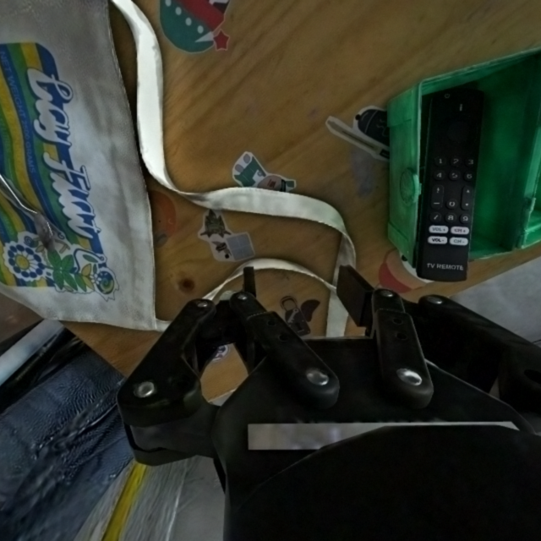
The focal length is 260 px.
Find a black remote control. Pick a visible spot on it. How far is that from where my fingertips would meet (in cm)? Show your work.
Where the fingertips would meet: at (296, 276), depth ≈ 17.1 cm
Black remote control: at (447, 206), depth ≈ 20.7 cm
Ahead = object depth - fingertip depth = 20.7 - 17.1 = 3.6 cm
Right of the fingertips ≈ 12.9 cm
Down from the fingertips ≈ -5.5 cm
Straight-line distance = √(ahead² + right² + down²) = √(3.6² + 12.9² + (-5.5)²) = 14.5 cm
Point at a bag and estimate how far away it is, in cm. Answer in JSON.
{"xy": [53, 72], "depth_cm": 23.6}
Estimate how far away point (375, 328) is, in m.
0.100
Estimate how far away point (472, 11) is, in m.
0.195
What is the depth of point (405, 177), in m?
0.207
